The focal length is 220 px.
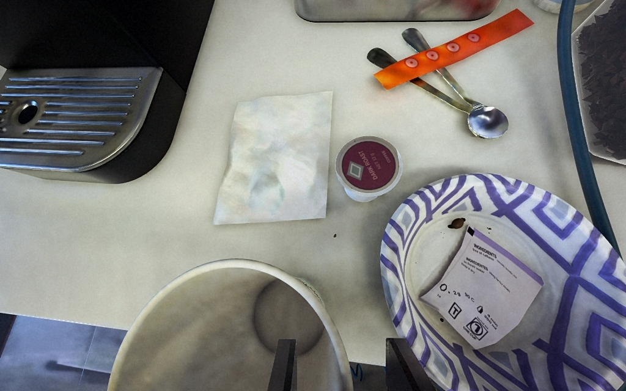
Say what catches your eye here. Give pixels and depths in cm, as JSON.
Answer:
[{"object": "paper packet", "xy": [502, 295], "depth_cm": 16.4}, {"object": "blue cable", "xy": [581, 162], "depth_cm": 17.2}, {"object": "white napkin", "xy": [291, 178], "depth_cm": 21.7}, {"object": "metal spoon", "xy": [484, 115], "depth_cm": 20.6}, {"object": "drip tray", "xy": [118, 104], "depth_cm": 21.3}]

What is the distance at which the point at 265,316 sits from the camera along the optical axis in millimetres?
181

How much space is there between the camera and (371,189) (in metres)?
0.161

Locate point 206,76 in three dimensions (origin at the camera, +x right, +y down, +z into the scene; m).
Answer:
(-0.131, -0.148, 0.269)

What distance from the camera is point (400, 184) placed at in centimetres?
20.5

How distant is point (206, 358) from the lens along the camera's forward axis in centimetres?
12.4

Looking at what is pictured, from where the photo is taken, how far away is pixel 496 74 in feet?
0.741

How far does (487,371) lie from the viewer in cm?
14.5

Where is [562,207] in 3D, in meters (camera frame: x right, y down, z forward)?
(0.173, 0.008, 0.151)

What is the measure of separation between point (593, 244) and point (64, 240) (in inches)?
17.86

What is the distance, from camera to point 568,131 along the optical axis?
7.08 inches

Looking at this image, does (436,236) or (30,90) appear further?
(30,90)

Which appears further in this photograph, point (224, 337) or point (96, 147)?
point (96, 147)

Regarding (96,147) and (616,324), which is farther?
(96,147)

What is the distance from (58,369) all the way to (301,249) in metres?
1.637

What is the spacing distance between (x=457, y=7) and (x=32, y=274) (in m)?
0.525

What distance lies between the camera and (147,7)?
8.07 inches

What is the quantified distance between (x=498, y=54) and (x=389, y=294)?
275 millimetres
